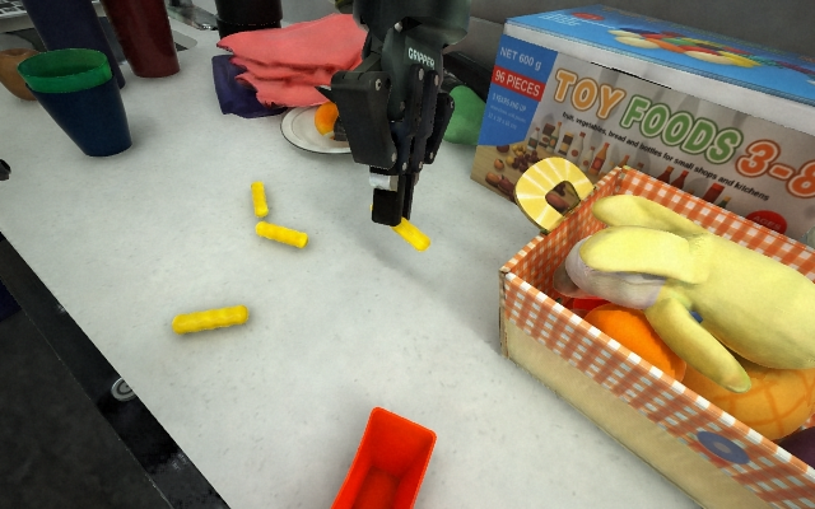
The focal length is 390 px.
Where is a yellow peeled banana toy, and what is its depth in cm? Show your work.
Position in the image: (698, 267)
Edge pixels: (671, 349), (727, 239)
Span in pixels = √((727 − 671)² + (349 − 239)²) = 123 px
Physical span ≈ 6.3 cm
Depth = focal length × physical span / span in pixels = 390 × 6.3 / 123 = 20.0 cm
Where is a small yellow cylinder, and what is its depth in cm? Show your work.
Position in the image: (401, 229)
Edge pixels: (399, 224), (427, 247)
Span in pixels = √((427 − 399)² + (247 − 224)²) = 36 px
Physical span ≈ 2.7 cm
Depth = focal length × physical span / span in pixels = 390 × 2.7 / 36 = 29.2 cm
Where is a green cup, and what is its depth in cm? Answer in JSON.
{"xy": [66, 64], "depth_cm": 43.9}
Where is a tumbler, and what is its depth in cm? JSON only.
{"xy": [158, 60], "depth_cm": 60.5}
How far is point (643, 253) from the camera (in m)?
0.195
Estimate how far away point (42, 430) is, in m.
1.052
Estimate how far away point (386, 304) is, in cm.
33.6
